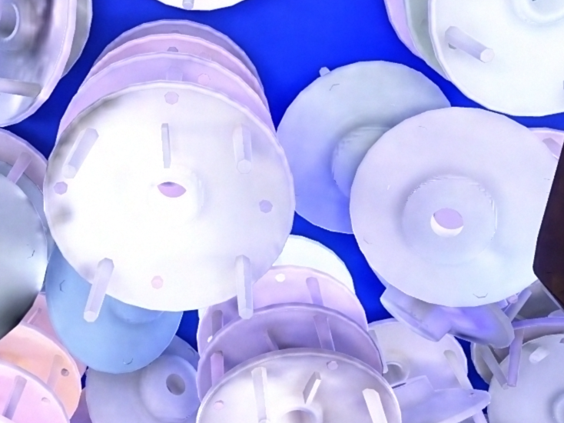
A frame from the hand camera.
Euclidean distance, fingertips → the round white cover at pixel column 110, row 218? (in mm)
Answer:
About 153 millimeters.
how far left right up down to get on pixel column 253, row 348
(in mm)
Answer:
20 millimeters to the right, 155 millimeters down.
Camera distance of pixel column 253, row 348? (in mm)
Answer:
About 290 millimeters.
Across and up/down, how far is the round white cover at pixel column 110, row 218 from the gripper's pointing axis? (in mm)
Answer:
36 millimeters to the left, 72 millimeters down.
